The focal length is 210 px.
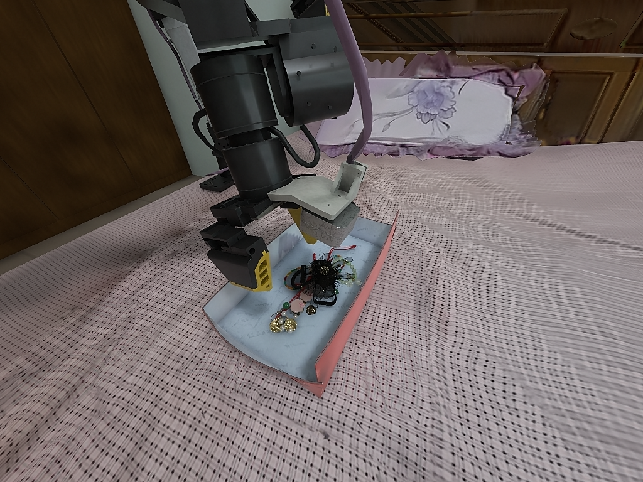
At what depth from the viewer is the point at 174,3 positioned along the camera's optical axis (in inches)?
4.54

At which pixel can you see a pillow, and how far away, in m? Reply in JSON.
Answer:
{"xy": [466, 128], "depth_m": 0.674}

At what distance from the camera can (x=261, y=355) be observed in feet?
0.81

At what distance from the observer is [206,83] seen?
151 millimetres

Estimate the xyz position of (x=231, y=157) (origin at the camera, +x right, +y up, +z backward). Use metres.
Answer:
(-0.078, 0.073, -0.178)

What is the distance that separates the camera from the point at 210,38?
0.12m

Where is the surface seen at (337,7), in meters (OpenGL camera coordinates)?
(0.006, 0.082, -0.072)

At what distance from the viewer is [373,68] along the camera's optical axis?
2.827 feet

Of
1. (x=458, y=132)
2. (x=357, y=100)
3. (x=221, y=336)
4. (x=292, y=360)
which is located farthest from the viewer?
(x=357, y=100)

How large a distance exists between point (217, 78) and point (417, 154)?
677 mm

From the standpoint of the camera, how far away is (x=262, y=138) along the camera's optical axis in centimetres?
18.2

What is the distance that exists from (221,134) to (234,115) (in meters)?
0.02

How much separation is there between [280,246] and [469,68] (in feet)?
3.19

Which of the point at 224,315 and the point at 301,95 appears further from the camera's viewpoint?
the point at 224,315

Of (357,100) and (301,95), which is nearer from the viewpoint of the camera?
(301,95)

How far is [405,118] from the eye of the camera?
2.417 ft

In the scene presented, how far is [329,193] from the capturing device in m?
0.18

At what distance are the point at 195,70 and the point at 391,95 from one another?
0.85 meters
